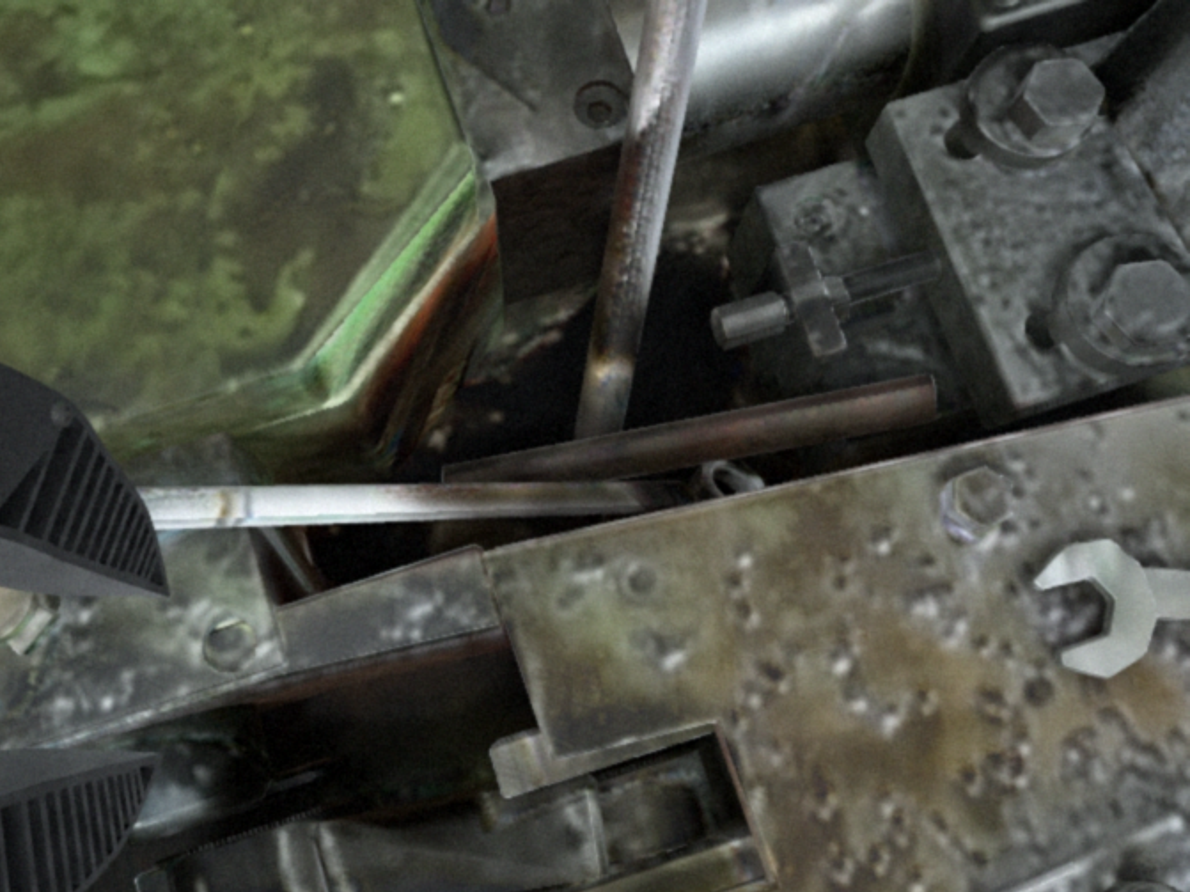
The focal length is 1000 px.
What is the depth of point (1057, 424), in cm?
28.5
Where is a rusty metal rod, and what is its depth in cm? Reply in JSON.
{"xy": [891, 410], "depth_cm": 32.6}
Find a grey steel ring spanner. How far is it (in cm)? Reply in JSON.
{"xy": [240, 502], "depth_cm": 27.7}
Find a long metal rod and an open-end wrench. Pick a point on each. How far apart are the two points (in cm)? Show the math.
Long metal rod: pixel (655, 75), depth ≈ 28.6 cm
Open-end wrench: pixel (1130, 589), depth ≈ 26.7 cm
Difference in the image plane ≈ 19.2 cm
Depth difference = 28.6 - 26.7 = 1.9 cm
Total distance = √(difference in the image plane² + depth difference²) = √(19.2² + 1.9²) = 19.3 cm
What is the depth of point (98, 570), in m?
0.16
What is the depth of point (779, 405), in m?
0.33
